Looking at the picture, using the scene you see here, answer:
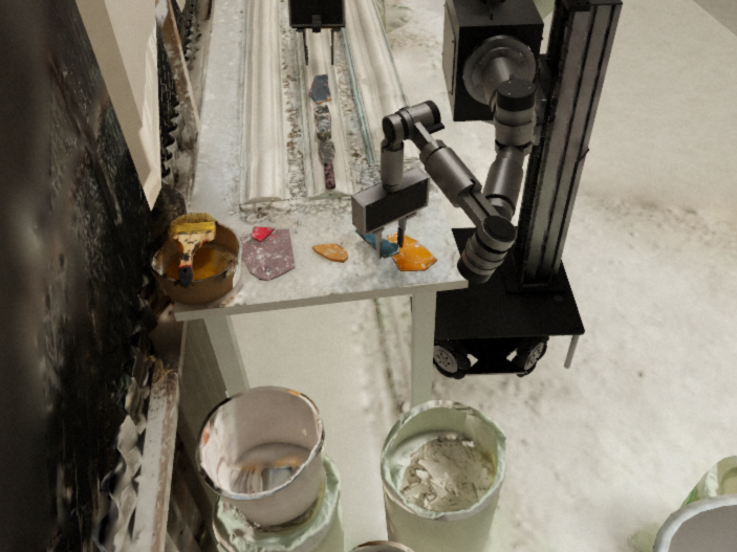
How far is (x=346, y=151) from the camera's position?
173.2cm

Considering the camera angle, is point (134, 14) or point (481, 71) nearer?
point (134, 14)

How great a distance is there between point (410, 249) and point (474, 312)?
60.8 centimetres

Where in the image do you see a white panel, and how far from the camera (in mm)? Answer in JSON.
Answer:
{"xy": [132, 75], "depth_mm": 1057}

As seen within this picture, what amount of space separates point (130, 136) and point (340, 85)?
0.994m

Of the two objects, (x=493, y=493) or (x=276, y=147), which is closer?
(x=493, y=493)

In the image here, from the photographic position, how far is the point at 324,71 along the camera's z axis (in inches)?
79.93

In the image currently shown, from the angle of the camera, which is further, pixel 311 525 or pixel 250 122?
pixel 250 122

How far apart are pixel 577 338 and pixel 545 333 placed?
0.108 metres

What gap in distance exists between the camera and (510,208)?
113.7 cm

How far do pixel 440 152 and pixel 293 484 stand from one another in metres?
0.729

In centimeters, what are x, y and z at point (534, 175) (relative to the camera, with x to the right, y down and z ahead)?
(46.5, -28.2, 180.8)

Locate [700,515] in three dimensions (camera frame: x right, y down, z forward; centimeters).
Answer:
(64.7, 46.7, 124.7)

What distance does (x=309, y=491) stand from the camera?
1470 mm

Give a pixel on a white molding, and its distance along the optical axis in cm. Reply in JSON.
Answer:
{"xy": [264, 128], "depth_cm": 179.1}

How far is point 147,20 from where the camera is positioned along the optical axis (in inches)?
47.29

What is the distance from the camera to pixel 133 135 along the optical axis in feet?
3.724

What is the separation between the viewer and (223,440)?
1501mm

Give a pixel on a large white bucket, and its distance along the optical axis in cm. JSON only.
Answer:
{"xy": [262, 432], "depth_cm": 158.3}

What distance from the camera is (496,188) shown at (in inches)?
45.55
